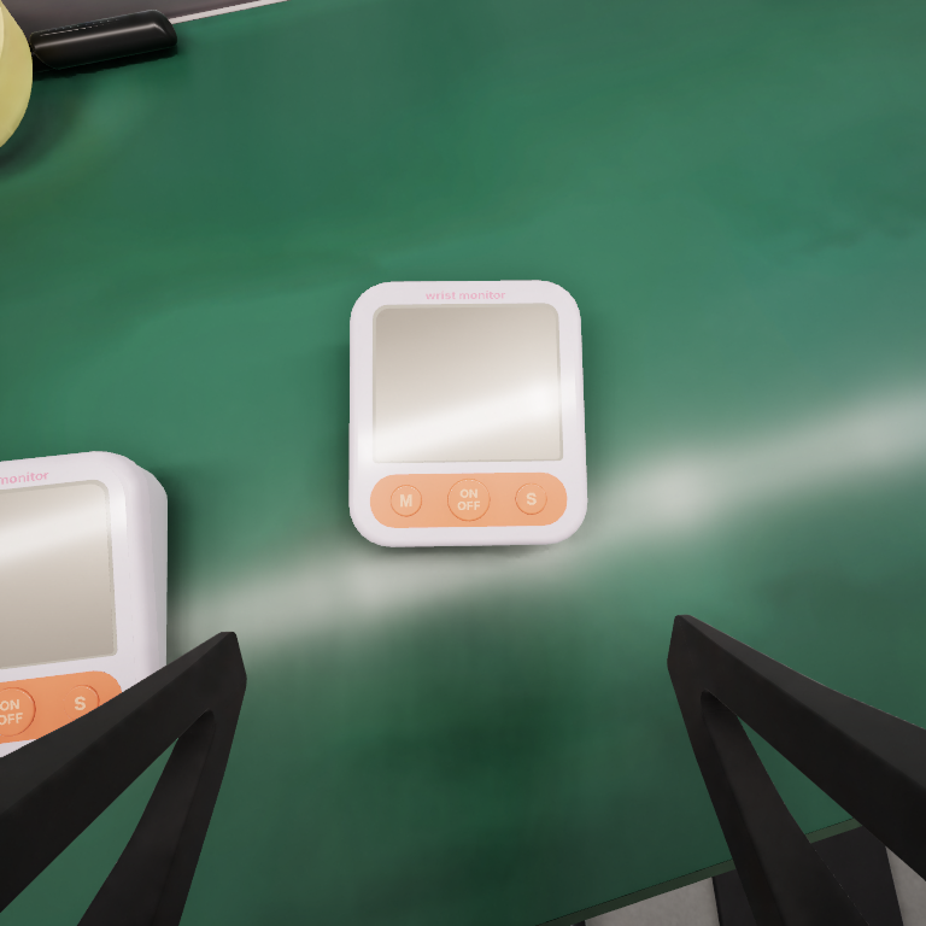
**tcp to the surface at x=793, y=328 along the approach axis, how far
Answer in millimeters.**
It's 106 mm.

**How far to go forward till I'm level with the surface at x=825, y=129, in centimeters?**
About 15.8 cm along the axis.

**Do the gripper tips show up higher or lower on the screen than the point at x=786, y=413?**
The gripper tips are lower in the camera image.

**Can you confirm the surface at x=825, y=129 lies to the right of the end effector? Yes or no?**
Yes

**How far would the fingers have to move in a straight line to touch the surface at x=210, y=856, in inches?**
That's about 4.4 in.

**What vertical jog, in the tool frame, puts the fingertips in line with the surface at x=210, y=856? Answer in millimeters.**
Move the gripper 85 mm down.

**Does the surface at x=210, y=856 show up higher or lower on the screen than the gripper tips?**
The surface at x=210, y=856 is lower in the picture.

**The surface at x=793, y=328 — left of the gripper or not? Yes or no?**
No

